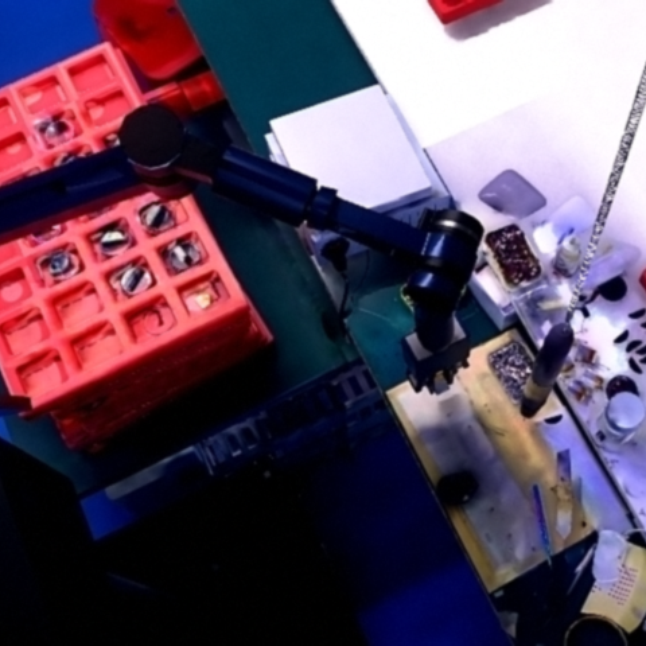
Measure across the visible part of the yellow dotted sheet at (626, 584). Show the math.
Physical size ≈ 10.9 cm
Edges: (610, 619), (644, 548)
Size in pixels = sqrt((644 - 610)^2 + (619 - 548)^2) = 79 px
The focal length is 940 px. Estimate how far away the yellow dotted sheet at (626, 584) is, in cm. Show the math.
Distance from the camera = focal length * physical size / size in pixels = 940 * 10.9 / 79 = 129.7 cm
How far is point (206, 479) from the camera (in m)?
1.960
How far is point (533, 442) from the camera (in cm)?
138.4
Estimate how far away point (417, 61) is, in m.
1.542
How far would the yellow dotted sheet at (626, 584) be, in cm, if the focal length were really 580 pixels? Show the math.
Distance from the camera = focal length * physical size / size in pixels = 580 * 10.9 / 79 = 80.0 cm
